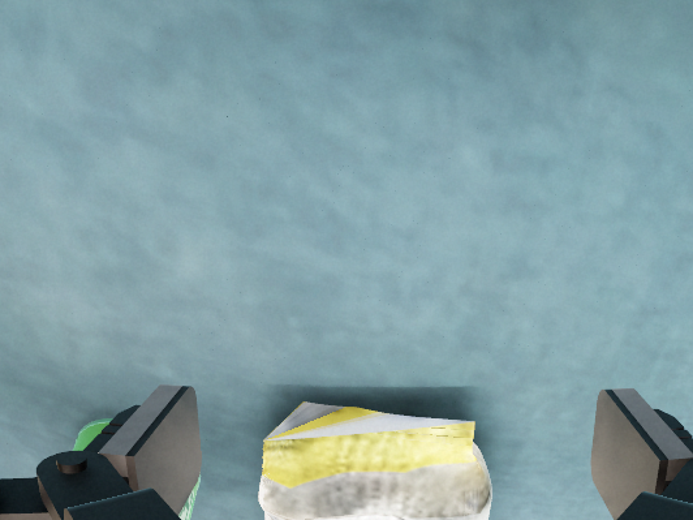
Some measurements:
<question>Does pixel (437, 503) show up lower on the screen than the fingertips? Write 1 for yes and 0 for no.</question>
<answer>1</answer>
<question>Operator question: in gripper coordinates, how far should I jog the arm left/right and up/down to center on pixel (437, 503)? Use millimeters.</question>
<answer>17 mm right, then 87 mm down</answer>
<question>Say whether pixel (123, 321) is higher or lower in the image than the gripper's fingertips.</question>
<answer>higher</answer>
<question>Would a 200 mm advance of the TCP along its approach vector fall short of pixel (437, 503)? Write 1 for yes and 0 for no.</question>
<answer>0</answer>
